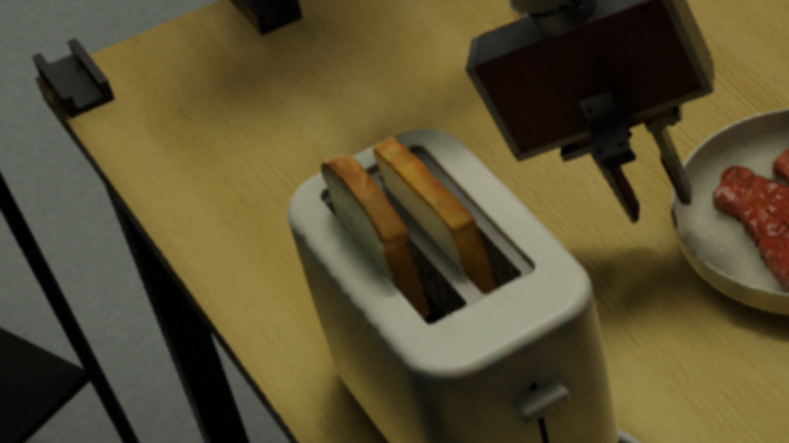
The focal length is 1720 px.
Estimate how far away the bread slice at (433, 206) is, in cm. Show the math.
Real size ≈ 11.3 cm
Opposite edges: (378, 144), (489, 268)
Size in pixels = √((489 - 378)² + (268 - 144)²) = 166 px
Distance = focal length · real size / size in pixels = 1720 · 11.3 / 166 = 117.1 cm
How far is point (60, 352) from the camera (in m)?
2.31
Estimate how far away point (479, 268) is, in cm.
108.4
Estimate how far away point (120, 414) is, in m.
2.04
